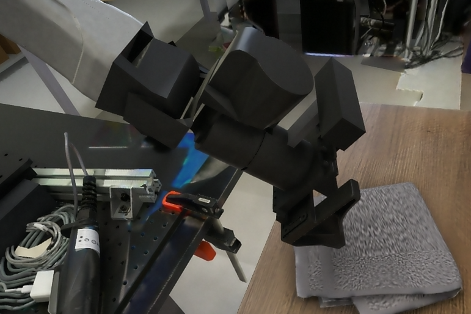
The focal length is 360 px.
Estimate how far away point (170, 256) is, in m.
0.523
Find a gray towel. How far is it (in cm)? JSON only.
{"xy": [395, 226], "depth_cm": 47.7}
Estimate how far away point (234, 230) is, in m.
1.428
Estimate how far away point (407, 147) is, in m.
0.597
